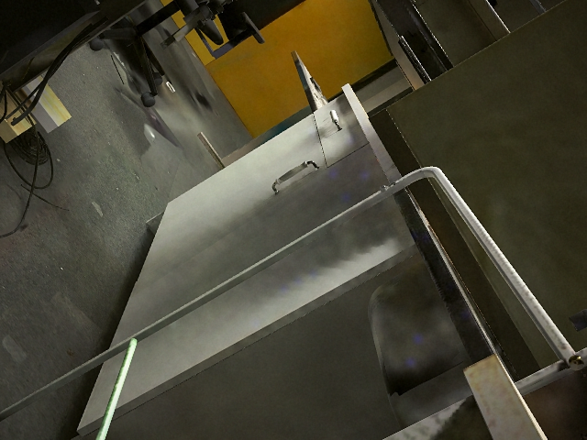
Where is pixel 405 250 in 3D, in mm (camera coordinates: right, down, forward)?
(196, 54, 1123)

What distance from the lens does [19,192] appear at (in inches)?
67.99

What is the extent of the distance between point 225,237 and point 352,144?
42.3 cm

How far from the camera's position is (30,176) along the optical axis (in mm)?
1820

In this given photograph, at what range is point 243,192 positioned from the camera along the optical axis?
1936 mm

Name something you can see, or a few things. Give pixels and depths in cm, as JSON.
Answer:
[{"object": "grey cabinet", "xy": [302, 142], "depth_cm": 202.5}]

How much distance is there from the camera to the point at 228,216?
5.992 ft

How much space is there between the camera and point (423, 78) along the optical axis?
1.243m

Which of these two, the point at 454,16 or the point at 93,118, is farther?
the point at 93,118

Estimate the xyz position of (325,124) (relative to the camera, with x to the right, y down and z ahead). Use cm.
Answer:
(10.0, -30.4, 204.2)

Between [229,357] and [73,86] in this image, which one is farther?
[73,86]

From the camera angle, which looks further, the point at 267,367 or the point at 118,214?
the point at 118,214

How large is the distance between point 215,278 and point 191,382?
0.329 meters

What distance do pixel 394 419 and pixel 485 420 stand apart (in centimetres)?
89.9

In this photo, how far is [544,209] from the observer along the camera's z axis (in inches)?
43.28

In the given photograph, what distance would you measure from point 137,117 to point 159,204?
54.1cm

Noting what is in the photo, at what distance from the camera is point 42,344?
1.479 metres

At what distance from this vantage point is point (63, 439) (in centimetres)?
137.5
